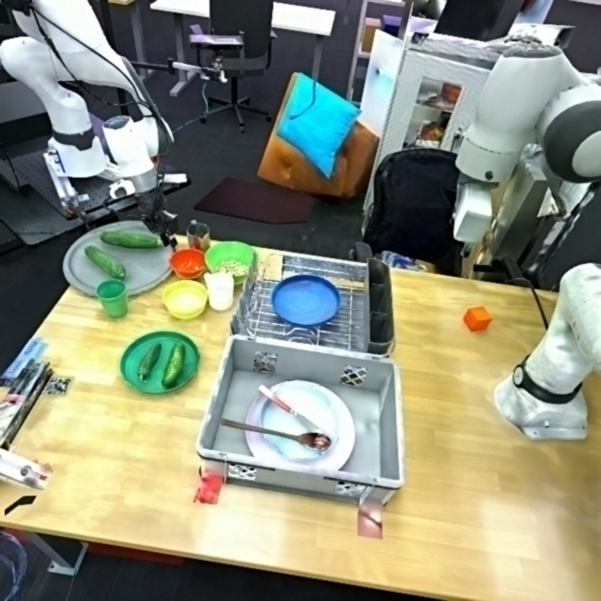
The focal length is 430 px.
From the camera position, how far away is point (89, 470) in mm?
865

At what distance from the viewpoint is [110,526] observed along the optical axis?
79.9 centimetres

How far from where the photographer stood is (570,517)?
0.900m

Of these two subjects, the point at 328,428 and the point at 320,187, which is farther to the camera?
the point at 320,187

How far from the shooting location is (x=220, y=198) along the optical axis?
292.0 centimetres

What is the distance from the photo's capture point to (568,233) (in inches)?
60.21

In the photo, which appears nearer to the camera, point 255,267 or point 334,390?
point 334,390

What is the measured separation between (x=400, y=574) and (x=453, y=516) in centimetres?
16.5

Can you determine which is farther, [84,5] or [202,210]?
[202,210]

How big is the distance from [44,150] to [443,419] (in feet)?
5.490

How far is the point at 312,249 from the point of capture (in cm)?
265.6

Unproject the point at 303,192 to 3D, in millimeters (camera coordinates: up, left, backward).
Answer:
(775, -24, -3082)

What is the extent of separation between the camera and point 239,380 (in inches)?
41.12

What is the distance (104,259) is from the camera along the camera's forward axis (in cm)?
123.7

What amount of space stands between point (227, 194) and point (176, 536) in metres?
2.476

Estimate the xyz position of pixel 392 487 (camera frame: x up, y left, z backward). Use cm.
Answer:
(-34.7, -17.0, -79.2)

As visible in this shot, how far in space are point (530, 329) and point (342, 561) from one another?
0.876 meters
